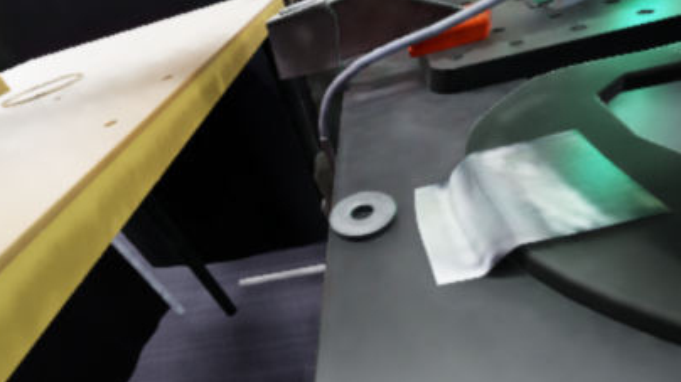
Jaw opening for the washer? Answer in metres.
0.019m
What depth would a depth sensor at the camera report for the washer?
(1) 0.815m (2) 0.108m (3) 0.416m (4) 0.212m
2
